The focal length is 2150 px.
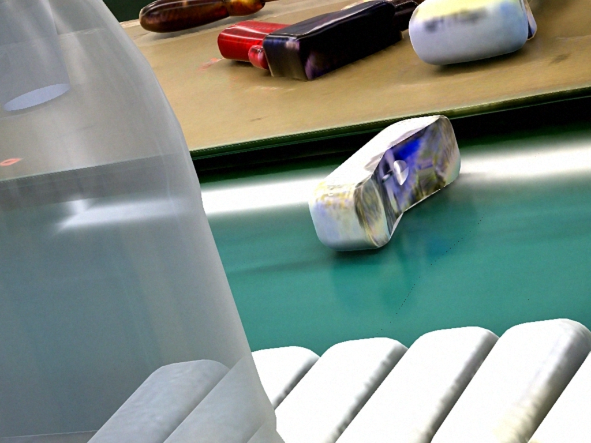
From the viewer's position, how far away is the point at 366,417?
0.581 metres

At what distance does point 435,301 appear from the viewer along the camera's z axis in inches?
30.94

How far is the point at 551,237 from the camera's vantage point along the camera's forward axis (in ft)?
2.671

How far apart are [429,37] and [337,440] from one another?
465mm

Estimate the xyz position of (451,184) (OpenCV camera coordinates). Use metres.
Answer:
(0.066, -0.015, 0.910)

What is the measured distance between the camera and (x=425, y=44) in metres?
1.018

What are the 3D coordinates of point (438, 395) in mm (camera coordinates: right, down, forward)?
(39, 47, 586)

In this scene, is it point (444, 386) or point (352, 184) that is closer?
point (444, 386)

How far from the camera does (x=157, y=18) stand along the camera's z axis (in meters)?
1.288

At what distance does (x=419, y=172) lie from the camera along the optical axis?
0.898 metres

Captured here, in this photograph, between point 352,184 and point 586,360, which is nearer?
point 586,360

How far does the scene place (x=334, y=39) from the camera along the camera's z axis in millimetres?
1087

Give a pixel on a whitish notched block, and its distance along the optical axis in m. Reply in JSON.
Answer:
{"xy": [387, 190], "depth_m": 0.879}

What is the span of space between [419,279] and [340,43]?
11.75 inches

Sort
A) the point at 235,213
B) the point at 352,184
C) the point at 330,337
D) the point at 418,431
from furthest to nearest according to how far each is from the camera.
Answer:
the point at 235,213, the point at 352,184, the point at 330,337, the point at 418,431

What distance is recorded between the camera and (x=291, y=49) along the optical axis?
1088 millimetres

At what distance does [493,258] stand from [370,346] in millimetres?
190

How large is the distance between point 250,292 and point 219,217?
0.114 metres
